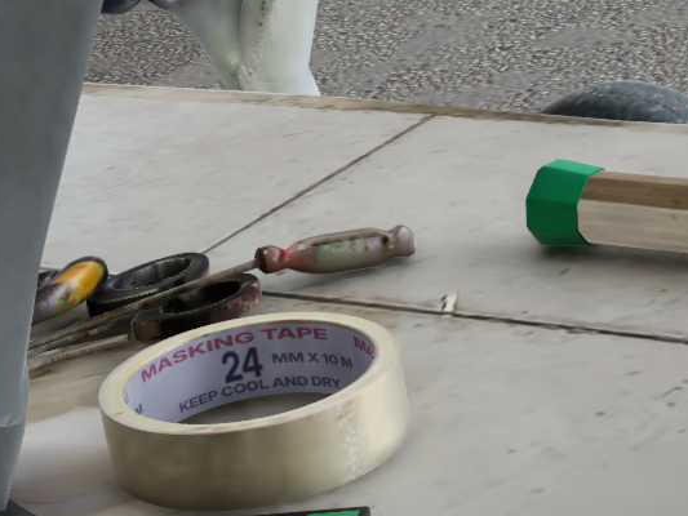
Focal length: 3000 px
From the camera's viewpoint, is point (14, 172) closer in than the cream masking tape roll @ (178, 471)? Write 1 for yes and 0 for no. 1
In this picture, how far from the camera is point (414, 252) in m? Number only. 1.043
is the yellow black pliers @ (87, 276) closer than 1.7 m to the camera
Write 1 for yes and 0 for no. 1
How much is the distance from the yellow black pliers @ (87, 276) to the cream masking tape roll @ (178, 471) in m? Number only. 0.176
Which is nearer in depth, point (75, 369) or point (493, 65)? point (75, 369)
